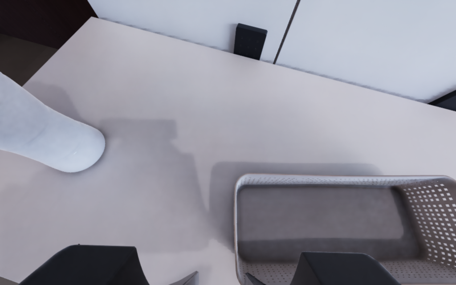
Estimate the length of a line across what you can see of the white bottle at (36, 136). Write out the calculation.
Real size ≈ 5.3 cm
Edge pixels: (25, 156), (53, 109)
Apparent size = √((53 - 25)² + (156 - 109)²) = 55 px
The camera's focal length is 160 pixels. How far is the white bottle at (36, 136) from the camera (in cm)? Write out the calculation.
Depth = focal length · real size / apparent size = 160 · 5.3 / 55 = 15.4 cm
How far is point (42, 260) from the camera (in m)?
0.176
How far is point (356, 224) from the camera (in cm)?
20.5
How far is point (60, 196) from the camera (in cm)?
20.0
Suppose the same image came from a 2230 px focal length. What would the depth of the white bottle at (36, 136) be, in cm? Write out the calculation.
Depth = focal length · real size / apparent size = 2230 · 5.3 / 55 = 214.9 cm
